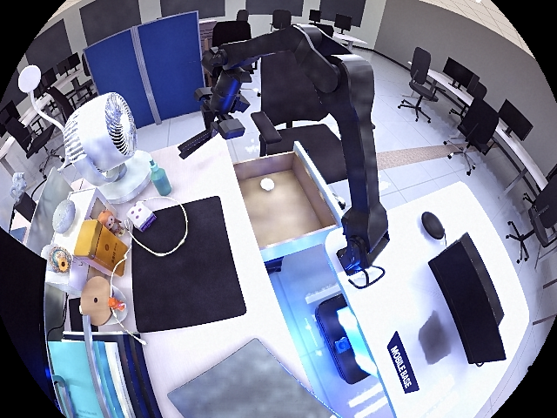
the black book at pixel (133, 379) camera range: 22.1 cm
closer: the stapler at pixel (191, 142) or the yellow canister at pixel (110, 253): the yellow canister
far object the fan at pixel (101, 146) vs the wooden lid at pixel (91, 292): the fan
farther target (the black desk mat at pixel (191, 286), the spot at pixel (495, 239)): the spot at pixel (495, 239)
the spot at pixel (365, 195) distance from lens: 28.5 cm
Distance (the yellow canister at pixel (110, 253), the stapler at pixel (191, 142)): 34.3 cm
